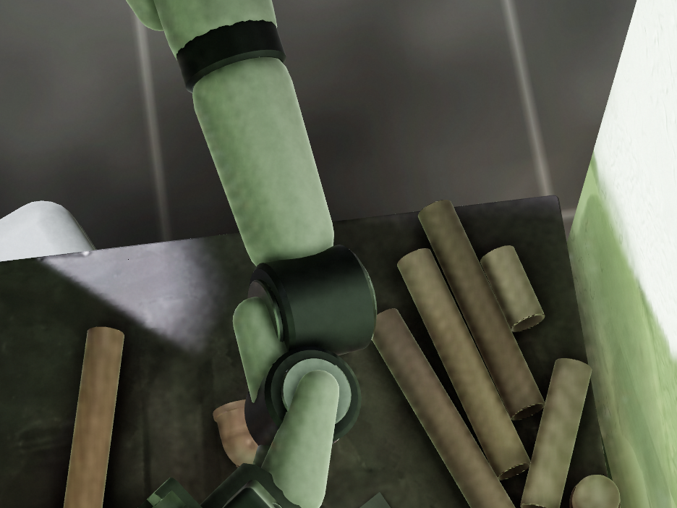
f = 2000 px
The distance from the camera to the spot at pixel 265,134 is 1.2 metres.
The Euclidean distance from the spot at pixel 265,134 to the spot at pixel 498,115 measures 1.1 metres.
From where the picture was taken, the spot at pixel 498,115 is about 2.3 metres away.
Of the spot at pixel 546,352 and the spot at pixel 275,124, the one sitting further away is the spot at pixel 546,352.
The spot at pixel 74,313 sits 1.4 metres from the camera.
